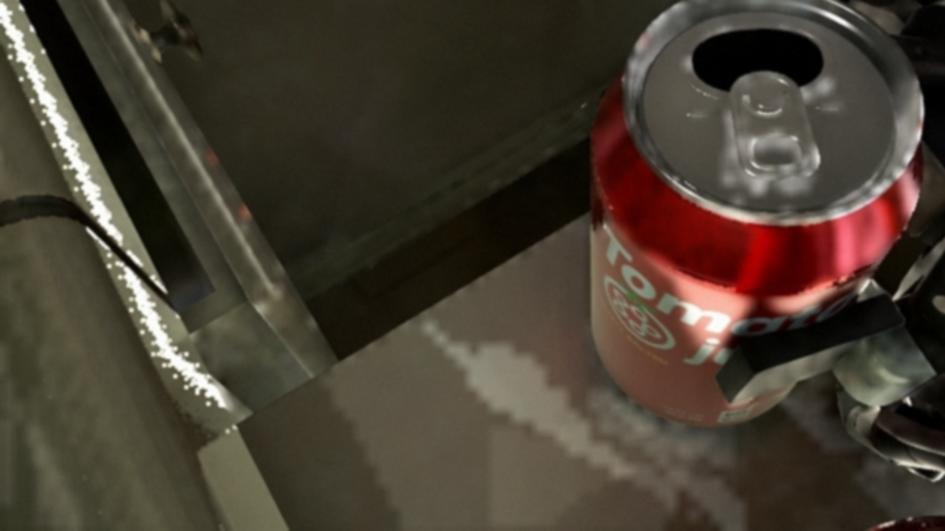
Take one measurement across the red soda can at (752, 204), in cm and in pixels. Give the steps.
Real size ≈ 6.2 cm
Opposite edges: (590, 204), (917, 204)
Apparent size = 917 - 590 = 327 px
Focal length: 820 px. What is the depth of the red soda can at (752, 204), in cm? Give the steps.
Distance = focal length · real size / apparent size = 820 · 6.2 / 327 = 15.5 cm
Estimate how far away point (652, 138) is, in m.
0.152
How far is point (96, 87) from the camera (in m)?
0.334
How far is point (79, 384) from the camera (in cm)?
14.2
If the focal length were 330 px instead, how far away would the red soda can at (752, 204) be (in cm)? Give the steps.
Distance = focal length · real size / apparent size = 330 · 6.2 / 327 = 6.3 cm
